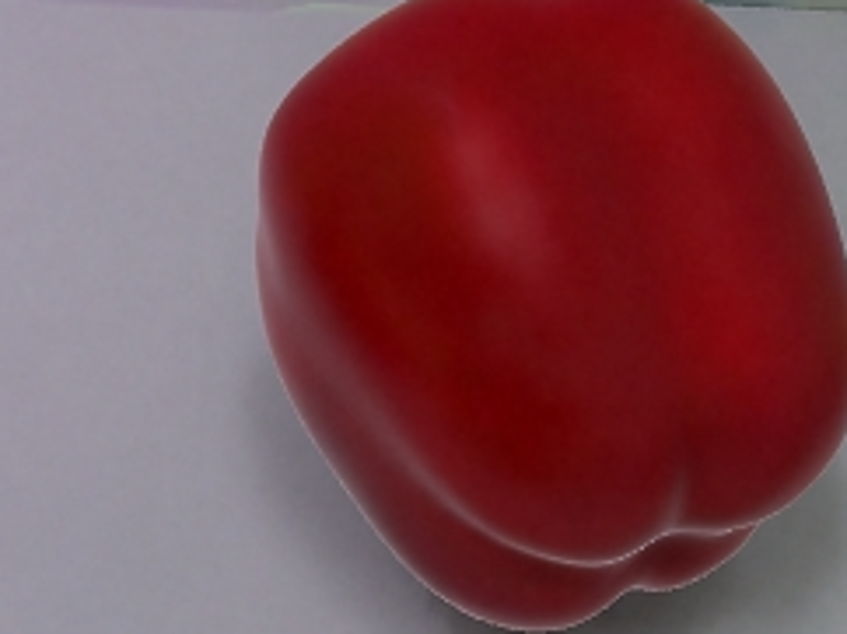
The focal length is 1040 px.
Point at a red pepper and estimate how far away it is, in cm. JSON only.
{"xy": [568, 260], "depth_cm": 11.4}
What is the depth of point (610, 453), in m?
0.11
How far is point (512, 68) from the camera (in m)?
0.12
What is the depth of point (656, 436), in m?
0.12
